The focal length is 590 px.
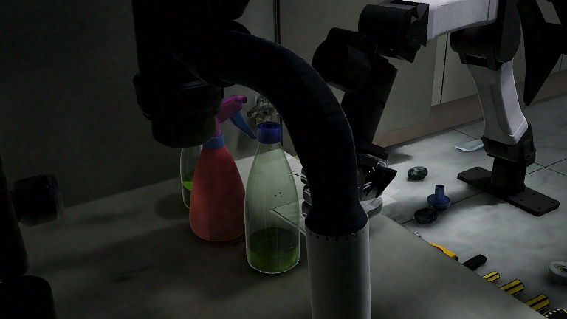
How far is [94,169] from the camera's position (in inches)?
36.66

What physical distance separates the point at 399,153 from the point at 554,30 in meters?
0.70

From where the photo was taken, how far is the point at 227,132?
104.3cm

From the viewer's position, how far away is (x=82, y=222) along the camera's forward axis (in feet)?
2.90

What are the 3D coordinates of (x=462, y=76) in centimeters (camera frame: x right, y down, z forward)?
(42.2, -19.6, 138.2)

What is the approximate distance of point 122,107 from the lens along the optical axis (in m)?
0.92

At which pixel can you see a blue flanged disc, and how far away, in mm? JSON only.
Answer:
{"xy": [435, 202], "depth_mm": 1114}

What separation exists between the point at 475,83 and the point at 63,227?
0.71 metres

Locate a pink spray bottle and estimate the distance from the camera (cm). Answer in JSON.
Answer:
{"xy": [212, 207], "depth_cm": 79.7}

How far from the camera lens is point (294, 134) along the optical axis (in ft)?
1.37

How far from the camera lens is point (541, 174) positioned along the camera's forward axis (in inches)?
49.29

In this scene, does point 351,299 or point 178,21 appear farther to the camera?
point 178,21

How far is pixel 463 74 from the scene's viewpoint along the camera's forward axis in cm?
138.1

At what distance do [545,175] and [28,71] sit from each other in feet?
3.35

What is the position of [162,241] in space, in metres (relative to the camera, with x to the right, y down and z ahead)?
(-0.173, 0.116, 0.835)

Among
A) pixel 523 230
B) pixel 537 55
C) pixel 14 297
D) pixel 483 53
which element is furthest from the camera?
pixel 523 230

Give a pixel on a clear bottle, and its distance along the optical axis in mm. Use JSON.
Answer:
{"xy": [275, 230], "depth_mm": 726}

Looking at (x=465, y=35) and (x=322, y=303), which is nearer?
(x=322, y=303)

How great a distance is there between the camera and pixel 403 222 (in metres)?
1.09

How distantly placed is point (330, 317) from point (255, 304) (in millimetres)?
273
